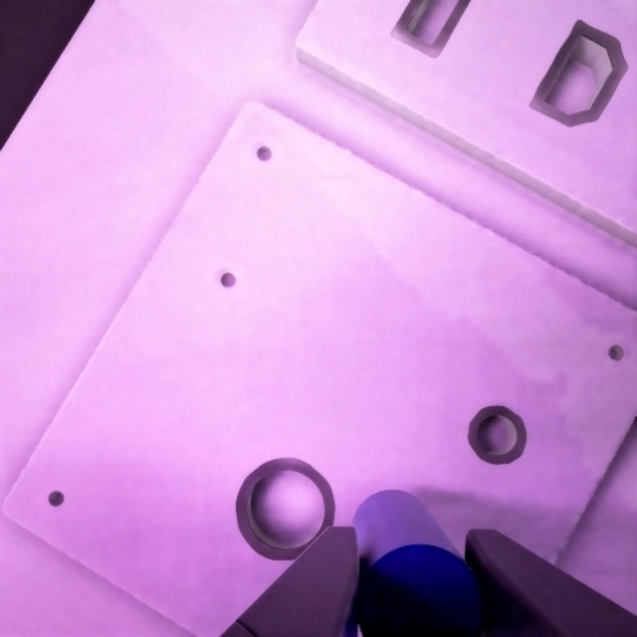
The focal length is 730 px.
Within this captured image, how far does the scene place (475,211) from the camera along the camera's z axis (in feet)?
0.569

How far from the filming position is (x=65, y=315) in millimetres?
174

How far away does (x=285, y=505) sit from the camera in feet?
0.551

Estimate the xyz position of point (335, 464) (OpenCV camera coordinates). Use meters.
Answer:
(0.004, 0.032, 0.160)

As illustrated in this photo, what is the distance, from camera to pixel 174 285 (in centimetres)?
16.5

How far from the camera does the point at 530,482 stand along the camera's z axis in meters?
0.159

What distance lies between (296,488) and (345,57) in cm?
10.0

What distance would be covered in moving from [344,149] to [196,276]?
44mm

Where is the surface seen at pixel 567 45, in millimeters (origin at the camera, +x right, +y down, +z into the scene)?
(57, -63, 167)

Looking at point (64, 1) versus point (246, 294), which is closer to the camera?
point (246, 294)

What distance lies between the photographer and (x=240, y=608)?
15.8cm

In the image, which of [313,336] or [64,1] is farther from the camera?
[64,1]

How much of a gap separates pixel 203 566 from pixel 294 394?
0.042 metres

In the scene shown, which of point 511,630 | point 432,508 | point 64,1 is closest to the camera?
point 511,630

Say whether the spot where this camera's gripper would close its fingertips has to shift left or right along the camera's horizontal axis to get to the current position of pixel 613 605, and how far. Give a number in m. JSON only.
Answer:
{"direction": "right", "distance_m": 0.019}

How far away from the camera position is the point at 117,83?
17.9 cm

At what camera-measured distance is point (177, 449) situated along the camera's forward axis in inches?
6.37

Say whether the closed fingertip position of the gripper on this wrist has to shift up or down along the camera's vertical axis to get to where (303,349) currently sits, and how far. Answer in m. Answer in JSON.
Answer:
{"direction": "up", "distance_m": 0.029}

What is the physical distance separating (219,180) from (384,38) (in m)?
0.050

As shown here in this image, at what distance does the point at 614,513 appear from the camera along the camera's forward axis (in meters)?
0.166

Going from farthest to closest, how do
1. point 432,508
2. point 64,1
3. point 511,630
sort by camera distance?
point 64,1
point 432,508
point 511,630

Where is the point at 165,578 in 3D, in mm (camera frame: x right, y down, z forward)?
(-33, 57, 159)

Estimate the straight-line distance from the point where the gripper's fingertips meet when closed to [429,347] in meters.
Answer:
0.063

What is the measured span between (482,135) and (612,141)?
0.096ft

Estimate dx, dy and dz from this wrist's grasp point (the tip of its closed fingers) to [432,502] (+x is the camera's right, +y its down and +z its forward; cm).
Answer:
(1.3, 0.4, 5.2)

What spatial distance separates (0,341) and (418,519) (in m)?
0.114
